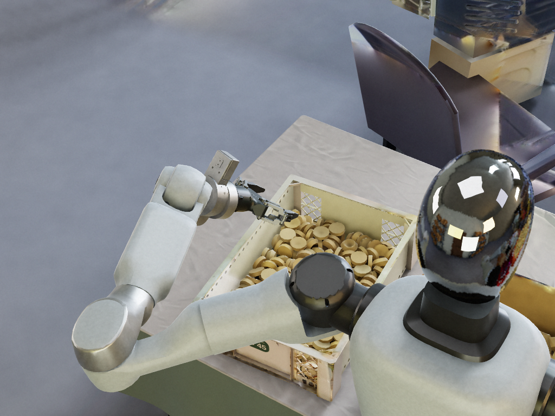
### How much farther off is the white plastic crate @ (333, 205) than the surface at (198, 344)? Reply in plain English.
The difference in camera distance, the white plastic crate @ (333, 205) minus the surface at (198, 344), is 0.77 m.

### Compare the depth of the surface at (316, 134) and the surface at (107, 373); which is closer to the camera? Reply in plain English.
In the depth comparison of the surface at (316, 134) and the surface at (107, 373), the closer one is the surface at (107, 373).

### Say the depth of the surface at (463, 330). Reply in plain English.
The estimated depth of the surface at (463, 330) from the camera is 1.29 m.

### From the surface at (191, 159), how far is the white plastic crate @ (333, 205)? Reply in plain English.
The real-world distance between the surface at (191, 159) and the white plastic crate @ (333, 205) is approximately 1.54 m.

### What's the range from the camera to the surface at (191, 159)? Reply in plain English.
In camera coordinates, the surface at (191, 159) has a depth of 3.70 m.

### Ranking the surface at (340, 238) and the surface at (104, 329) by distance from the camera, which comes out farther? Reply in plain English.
Between the surface at (104, 329) and the surface at (340, 238), the one that lies farther from the camera is the surface at (340, 238).

